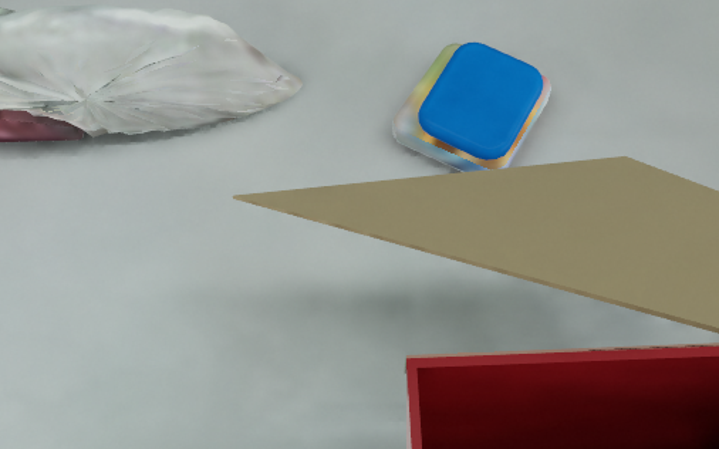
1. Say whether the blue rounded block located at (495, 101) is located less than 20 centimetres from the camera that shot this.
No.
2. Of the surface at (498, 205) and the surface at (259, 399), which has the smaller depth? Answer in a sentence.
Comparing the surface at (498, 205) and the surface at (259, 399), the smaller distance from the camera belongs to the surface at (498, 205).
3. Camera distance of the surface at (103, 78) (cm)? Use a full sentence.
The distance between the camera and the surface at (103, 78) comes out to 49.0 centimetres.
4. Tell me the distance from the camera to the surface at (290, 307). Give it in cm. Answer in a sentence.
The estimated depth of the surface at (290, 307) from the camera is 46.4 centimetres.
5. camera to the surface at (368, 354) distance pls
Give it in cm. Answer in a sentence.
From where the picture was taken, the surface at (368, 354) is about 44.2 centimetres away.
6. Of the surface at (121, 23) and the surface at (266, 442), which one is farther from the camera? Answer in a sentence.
Looking at the surface at (266, 442) and the surface at (121, 23), the one further back is the surface at (121, 23).
